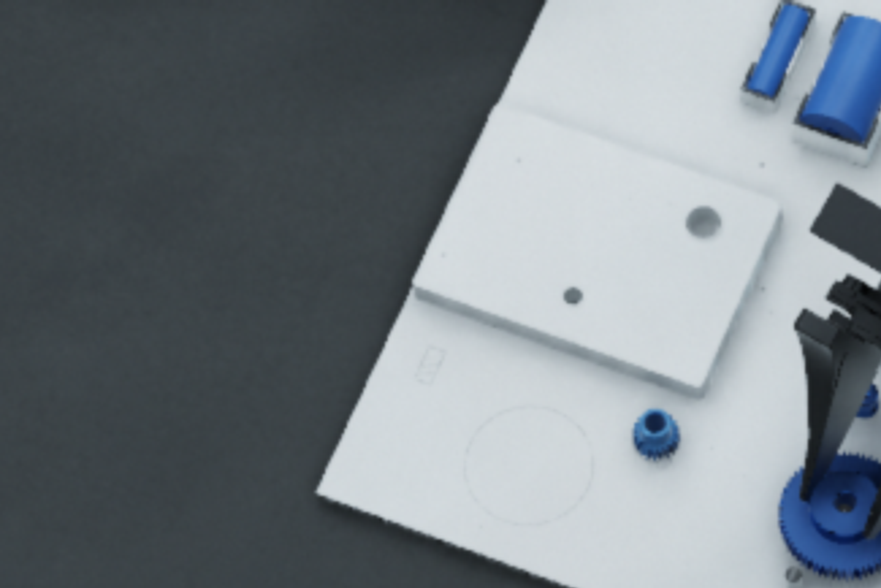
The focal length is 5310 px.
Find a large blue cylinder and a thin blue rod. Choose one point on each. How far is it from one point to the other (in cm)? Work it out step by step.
Large blue cylinder: pixel (830, 101), depth ≈ 256.2 cm
Thin blue rod: pixel (790, 20), depth ≈ 260.1 cm
Difference across the image ≈ 4.6 cm
Depth difference = 260.1 - 256.2 = 3.9 cm
Total distance = √(difference across the image² + depth difference²) = √(4.6² + 3.9²) = 6.0 cm
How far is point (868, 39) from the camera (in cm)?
257.4
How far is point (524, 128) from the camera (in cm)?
258.8
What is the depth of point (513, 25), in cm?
263.3
